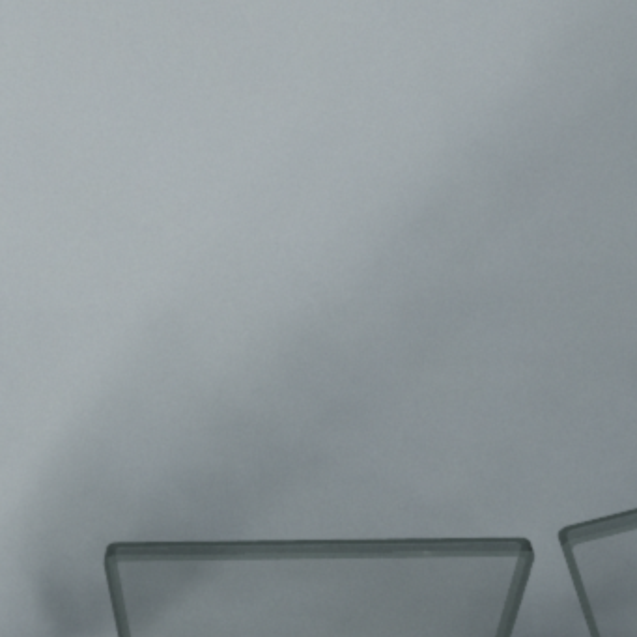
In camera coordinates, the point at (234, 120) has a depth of 2.5 inches.
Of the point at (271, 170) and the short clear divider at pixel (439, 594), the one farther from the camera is the short clear divider at pixel (439, 594).
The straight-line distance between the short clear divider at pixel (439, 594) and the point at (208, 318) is 2.0 inches.
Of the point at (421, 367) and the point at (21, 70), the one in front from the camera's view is the point at (21, 70).
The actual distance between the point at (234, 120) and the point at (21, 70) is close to 0.7 inches.
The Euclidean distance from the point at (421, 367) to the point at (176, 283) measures 1.0 inches.
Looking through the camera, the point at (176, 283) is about 2.9 inches away.
